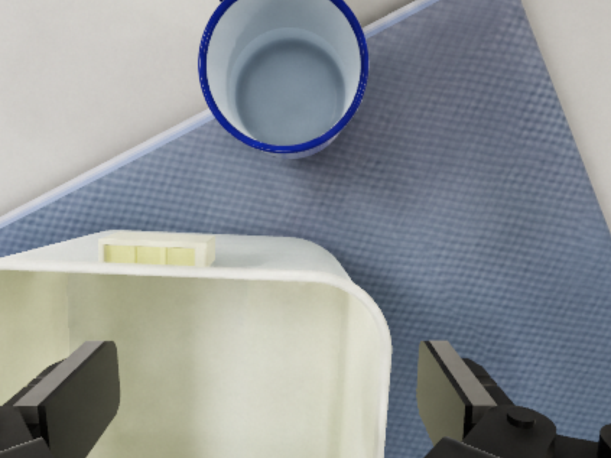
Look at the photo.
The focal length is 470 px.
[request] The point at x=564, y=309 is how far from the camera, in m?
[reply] 0.311 m
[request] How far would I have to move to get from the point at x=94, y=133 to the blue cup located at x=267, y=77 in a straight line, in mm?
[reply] 123 mm
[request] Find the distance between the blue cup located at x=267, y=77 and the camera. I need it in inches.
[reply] 11.3 in
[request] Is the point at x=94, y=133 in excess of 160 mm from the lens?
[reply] yes
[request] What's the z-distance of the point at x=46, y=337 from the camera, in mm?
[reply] 284 mm
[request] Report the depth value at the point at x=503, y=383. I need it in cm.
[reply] 31.8 cm
